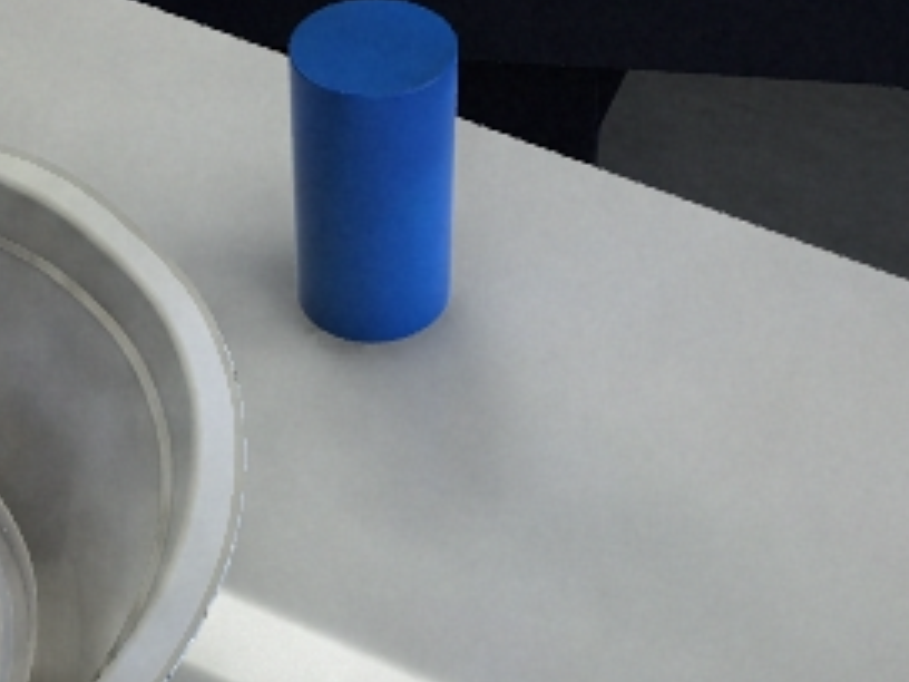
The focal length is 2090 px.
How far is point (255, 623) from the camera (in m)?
0.340
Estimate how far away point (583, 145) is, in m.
0.772
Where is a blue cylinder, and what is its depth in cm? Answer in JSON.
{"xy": [375, 275], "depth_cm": 37.9}
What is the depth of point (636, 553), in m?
0.359
